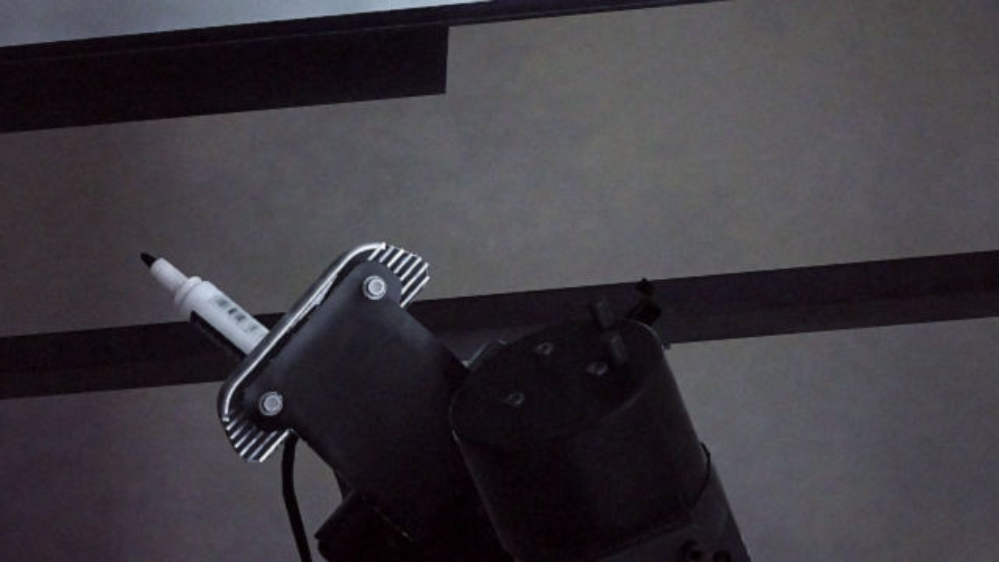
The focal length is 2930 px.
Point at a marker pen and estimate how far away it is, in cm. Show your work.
Pixel: (230, 319)
Edges: (184, 318), (212, 284)
Size in the image = sqrt((212 - 184)^2 + (318 - 284)^2) = 44 px
Physical size ≈ 1.5 cm
Depth = focal length * physical size / size in the image = 2930 * 1.5 / 44 = 99.9 cm
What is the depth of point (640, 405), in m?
0.769
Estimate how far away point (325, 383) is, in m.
0.857
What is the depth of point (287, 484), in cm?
89.8
